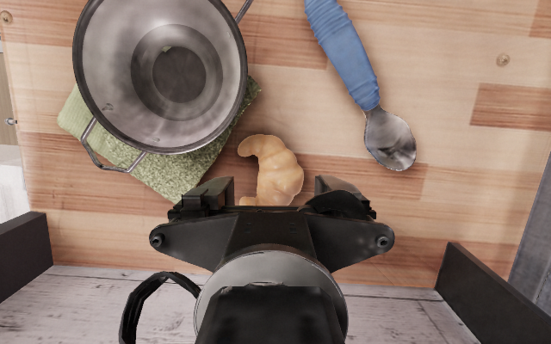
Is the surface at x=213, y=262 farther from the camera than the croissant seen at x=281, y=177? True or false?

false

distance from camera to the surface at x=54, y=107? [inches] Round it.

approximately 7 inches

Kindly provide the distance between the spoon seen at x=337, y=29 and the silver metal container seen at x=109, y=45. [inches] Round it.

approximately 5 inches

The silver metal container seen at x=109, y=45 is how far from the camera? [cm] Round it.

approximately 16 centimeters

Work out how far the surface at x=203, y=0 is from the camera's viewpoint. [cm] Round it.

approximately 14 centimeters

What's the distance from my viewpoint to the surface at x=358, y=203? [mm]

approximately 114 millimeters

